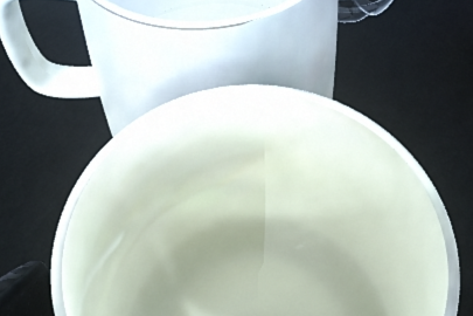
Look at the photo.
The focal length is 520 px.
(1) How far forward along the gripper's pointing direction does the blue-gray mug at column 265, row 266 sit relative to the gripper's fingertips, in mm?
Solution: 63
(2) In the eye-in-hand camera, how far vertically is the point at column 72, row 20 from the gripper's approach line, in mm? Use signs: + is up.
Solution: +43
(3) For the next grasp on the point at column 72, row 20, shift left or shift right?
Solution: left
(4) Determine the left-right offset of the blue-gray mug at column 265, row 266 from the fingertips. I need it in mm. Use signs: + is right.
Solution: -2
(5) What's the forward offset of the point at column 72, row 20 from the fingertips along the tool axis, in mm?
Solution: 179
